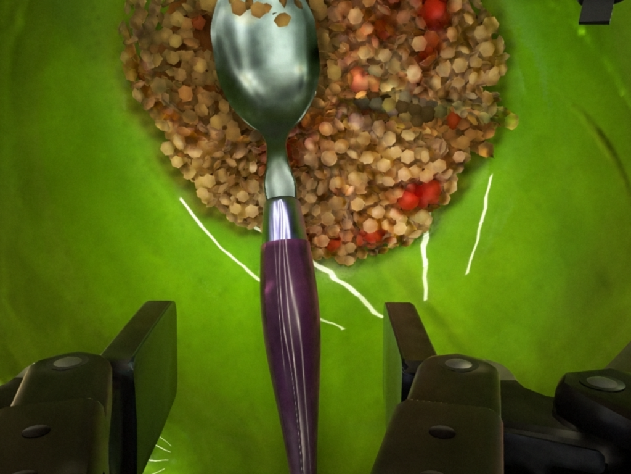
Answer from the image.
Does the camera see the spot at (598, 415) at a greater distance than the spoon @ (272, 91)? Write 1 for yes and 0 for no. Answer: 0
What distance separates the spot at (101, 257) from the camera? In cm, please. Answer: 19.4cm
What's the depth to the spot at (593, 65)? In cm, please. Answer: 17.8cm
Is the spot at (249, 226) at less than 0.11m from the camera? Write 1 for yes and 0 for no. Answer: 0
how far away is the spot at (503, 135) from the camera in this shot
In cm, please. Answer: 20.5cm
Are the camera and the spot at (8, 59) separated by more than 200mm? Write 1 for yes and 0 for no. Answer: 0
